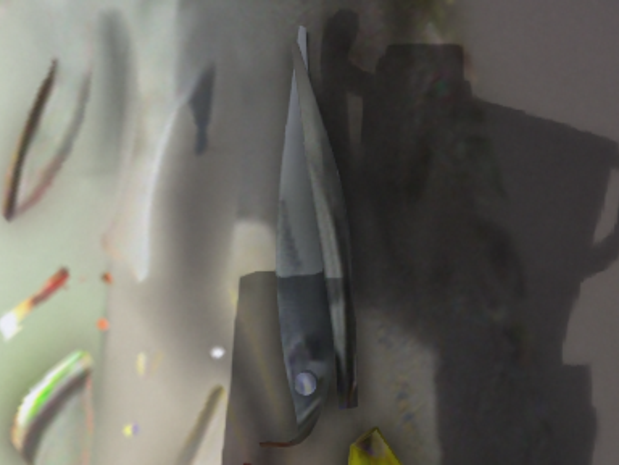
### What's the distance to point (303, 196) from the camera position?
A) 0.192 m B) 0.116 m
A)

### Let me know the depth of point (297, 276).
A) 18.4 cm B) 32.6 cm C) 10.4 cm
A)

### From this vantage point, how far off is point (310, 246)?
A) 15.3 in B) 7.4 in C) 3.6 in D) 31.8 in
B)

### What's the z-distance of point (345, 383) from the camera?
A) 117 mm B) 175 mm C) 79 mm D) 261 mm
B)

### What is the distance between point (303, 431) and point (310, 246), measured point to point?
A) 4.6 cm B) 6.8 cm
B)

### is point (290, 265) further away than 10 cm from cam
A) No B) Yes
B)

